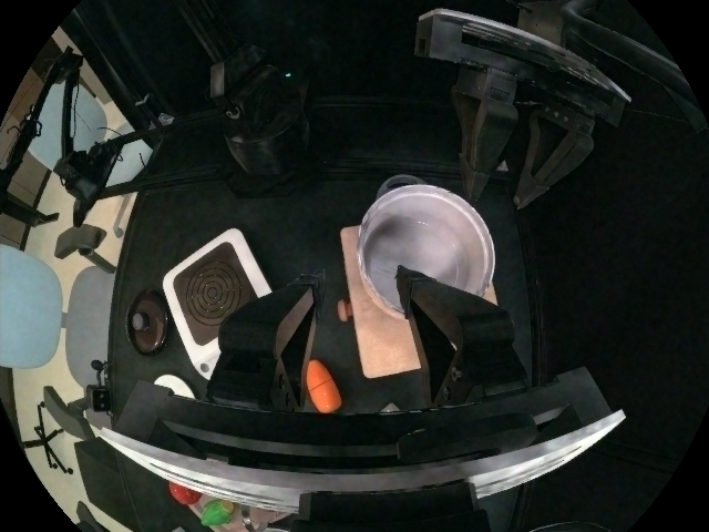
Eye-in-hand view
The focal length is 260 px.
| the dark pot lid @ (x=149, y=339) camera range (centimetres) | 31.5 |
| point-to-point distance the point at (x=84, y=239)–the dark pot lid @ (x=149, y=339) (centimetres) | 50.1 |
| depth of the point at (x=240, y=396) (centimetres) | 6.1 |
